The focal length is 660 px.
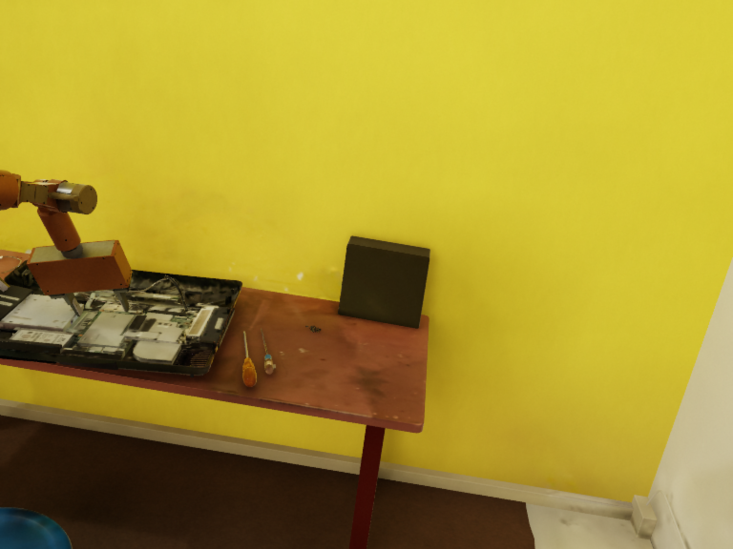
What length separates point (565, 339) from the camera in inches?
60.84

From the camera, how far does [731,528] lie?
127.3 cm

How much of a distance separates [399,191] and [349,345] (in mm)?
362

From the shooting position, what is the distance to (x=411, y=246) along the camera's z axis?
1.484 metres

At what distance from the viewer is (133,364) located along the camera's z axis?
1.138 metres

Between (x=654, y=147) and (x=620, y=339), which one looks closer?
(x=654, y=147)

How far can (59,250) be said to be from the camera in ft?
3.793

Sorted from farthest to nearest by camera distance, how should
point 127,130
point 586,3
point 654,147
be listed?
1. point 127,130
2. point 654,147
3. point 586,3

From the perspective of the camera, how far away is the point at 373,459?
1254 mm

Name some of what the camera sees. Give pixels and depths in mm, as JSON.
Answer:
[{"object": "black box", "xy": [371, 275], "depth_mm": 1451}]

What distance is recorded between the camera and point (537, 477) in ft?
5.561

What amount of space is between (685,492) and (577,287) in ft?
1.697

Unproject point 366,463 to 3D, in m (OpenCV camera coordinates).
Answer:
(-0.001, 0.361, 1.259)

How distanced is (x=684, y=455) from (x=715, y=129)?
730mm

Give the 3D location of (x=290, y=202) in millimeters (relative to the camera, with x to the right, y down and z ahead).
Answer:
(-172, -163, 1496)

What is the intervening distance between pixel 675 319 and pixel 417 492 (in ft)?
2.461

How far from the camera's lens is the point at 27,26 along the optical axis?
55.70 inches
